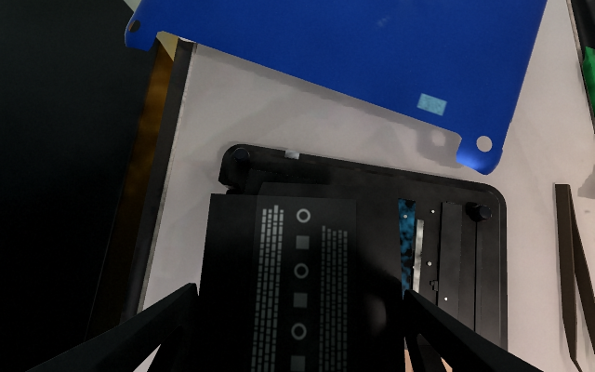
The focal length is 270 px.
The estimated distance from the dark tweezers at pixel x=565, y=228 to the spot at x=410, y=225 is 0.106 m.
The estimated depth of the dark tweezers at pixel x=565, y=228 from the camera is 0.172 m.
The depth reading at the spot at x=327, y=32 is 0.176 m.
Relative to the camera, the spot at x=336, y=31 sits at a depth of 0.176 m.
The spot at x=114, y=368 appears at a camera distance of 0.061 m.
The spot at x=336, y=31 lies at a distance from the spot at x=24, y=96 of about 0.334 m.
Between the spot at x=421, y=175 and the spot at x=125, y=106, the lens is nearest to the spot at x=421, y=175.
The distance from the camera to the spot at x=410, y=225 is 0.158 m.
